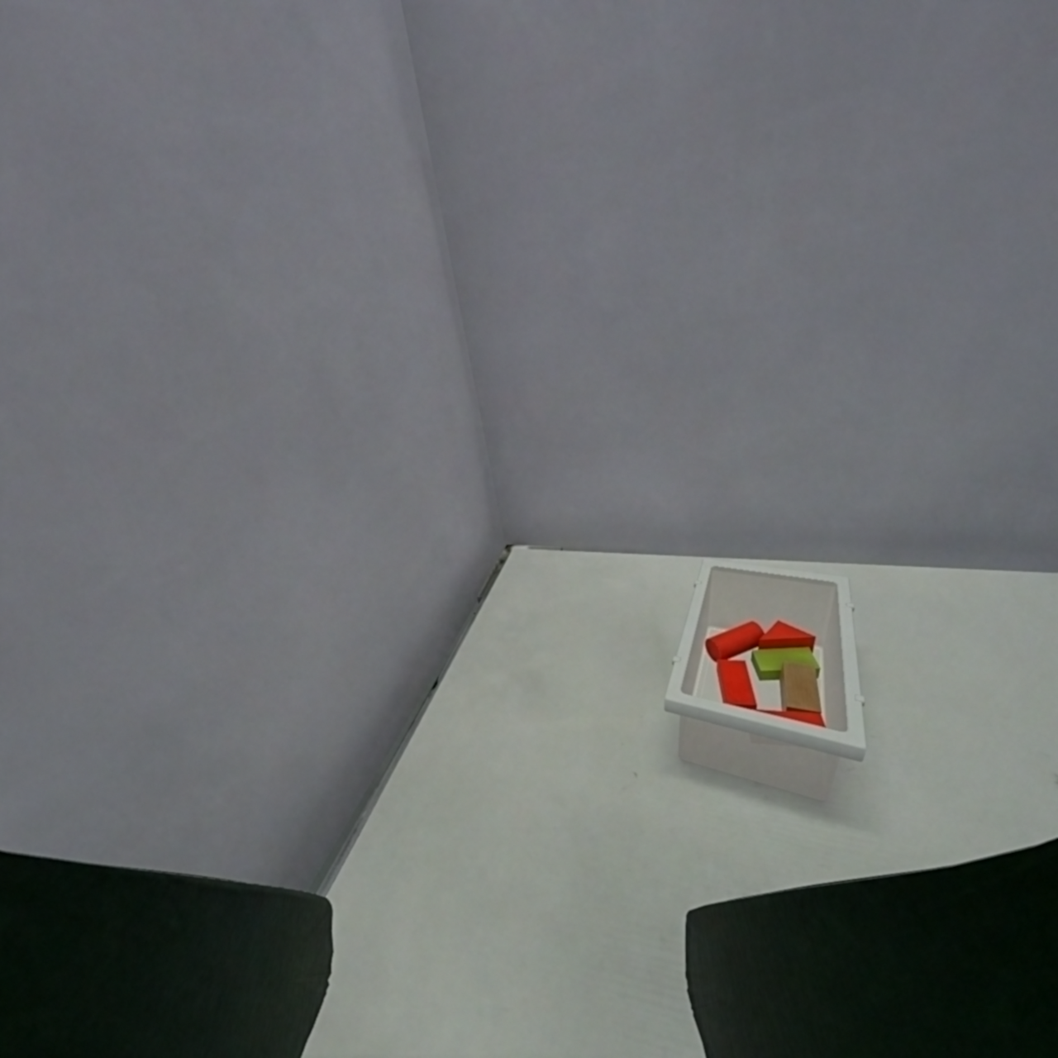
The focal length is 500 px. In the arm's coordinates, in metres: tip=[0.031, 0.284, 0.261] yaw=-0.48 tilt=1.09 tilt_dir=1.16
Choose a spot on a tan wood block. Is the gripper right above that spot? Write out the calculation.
Tan wood block: pixel (799, 699)
Going straight down, the gripper lands: below the picture
Gap right in the picture ≈ 0.185 m
Gap up in the picture ≈ 0.241 m
Picture right, in the arm's axes = (cos(yaw), sin(yaw)) = (cos(-0.48), sin(-0.48)) = (0.887, -0.462)
Picture up, in the arm's axes = (-sin(yaw), cos(yaw)) = (0.462, 0.887)
Move = gap right × picture right + gap up × picture up = 0.185 × (0.887, -0.462) + 0.241 × (0.462, 0.887) = (0.275, 0.128) m
Goal = tip + move = (0.031, 0.284) + (0.275, 0.128) = (0.306, 0.412) m
Distance to move = √(0.275² + 0.128²) = 0.303 m
Lined up (within 0.02 m)? 0.303 ≥ 0.02, so no
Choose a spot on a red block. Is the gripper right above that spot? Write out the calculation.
Red block: pixel (724, 644)
Going straight down, the gripper lands: below the picture
Gap right in the picture ≈ 0.149 m
Gap up in the picture ≈ 0.311 m
Picture right, in the arm's axes = (cos(yaw), sin(yaw)) = (cos(-0.48), sin(-0.48)) = (0.887, -0.462)
Picture up, in the arm's axes = (-sin(yaw), cos(yaw)) = (0.462, 0.887)
Move = gap right × picture right + gap up × picture up = 0.149 × (0.887, -0.462) + 0.311 × (0.462, 0.887) = (0.276, 0.207) m
Goal = tip + move = (0.031, 0.284) + (0.276, 0.207) = (0.307, 0.491) m
Distance to move = √(0.276² + 0.207²) = 0.345 m
Lined up (within 0.02 m)? 0.345 ≥ 0.02, so no
